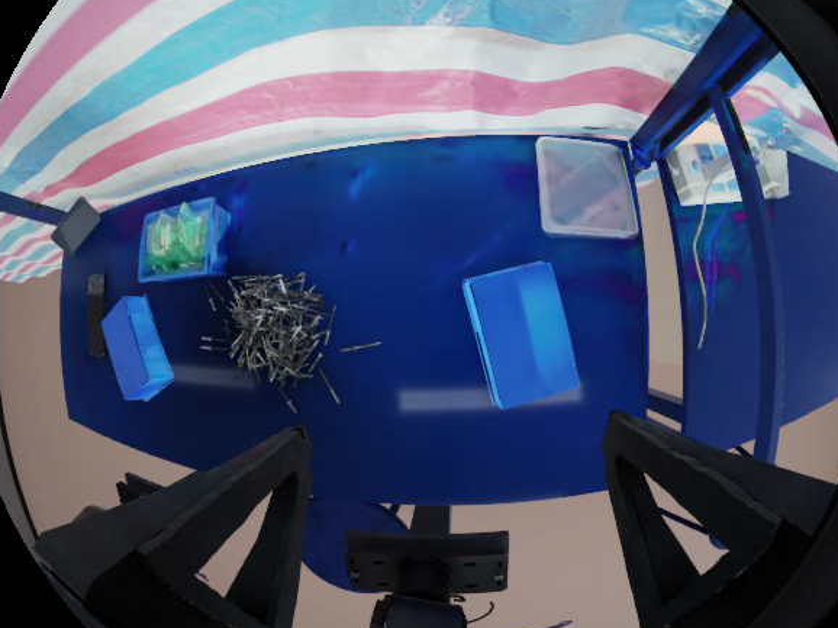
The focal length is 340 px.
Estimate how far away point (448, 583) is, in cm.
29.0
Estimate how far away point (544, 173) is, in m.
0.38
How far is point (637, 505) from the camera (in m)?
0.07
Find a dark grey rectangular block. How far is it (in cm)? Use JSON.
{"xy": [76, 234], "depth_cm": 36.3}
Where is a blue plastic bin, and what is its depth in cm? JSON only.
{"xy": [219, 255], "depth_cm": 36.1}
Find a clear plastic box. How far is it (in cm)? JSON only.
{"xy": [605, 208], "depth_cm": 38.0}
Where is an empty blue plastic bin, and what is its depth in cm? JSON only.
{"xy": [522, 361], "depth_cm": 32.5}
